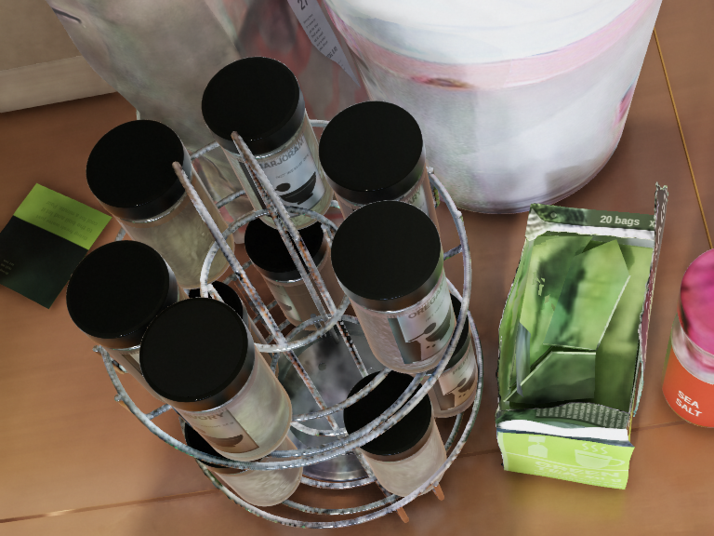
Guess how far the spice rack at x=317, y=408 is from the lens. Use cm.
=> 65 cm
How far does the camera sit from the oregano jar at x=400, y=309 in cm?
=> 44 cm
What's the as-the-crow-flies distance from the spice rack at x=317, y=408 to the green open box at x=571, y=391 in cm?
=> 16 cm
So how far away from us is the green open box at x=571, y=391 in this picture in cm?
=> 58 cm
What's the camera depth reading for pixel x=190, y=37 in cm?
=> 54 cm
